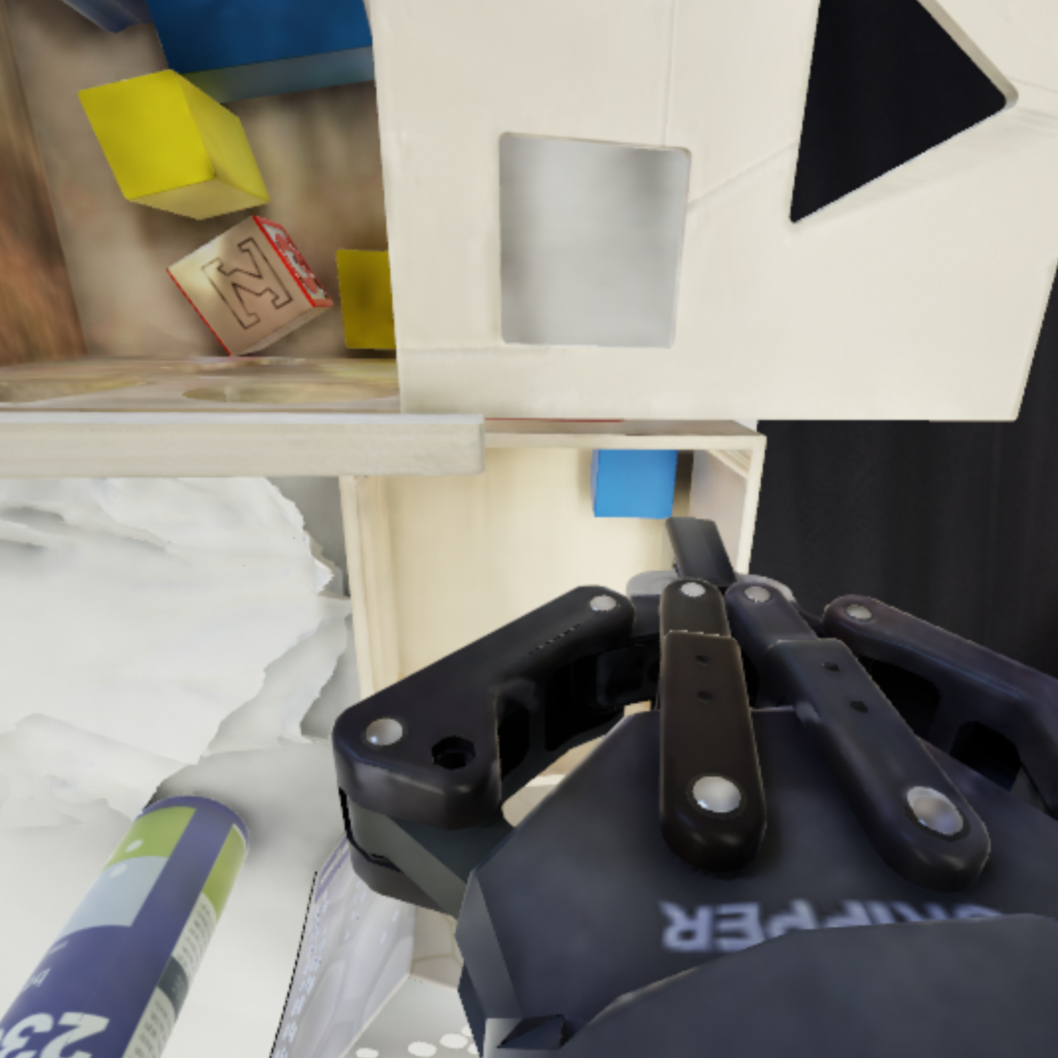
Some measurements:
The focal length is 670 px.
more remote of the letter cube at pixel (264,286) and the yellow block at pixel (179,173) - The letter cube
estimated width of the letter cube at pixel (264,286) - 4 centimeters
